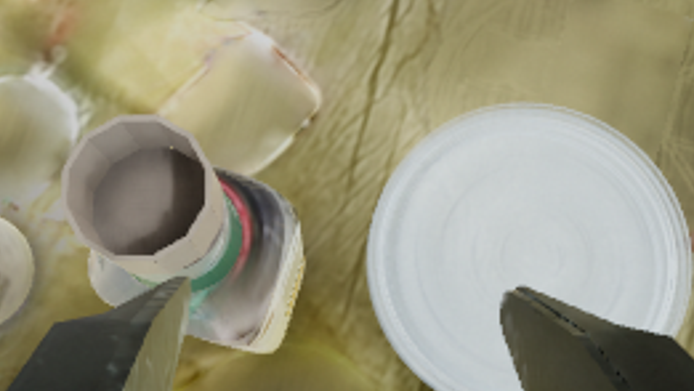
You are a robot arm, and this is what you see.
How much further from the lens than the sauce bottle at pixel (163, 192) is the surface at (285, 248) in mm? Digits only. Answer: 48
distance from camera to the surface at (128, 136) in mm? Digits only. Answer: 191
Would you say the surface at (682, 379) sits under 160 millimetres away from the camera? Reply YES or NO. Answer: YES
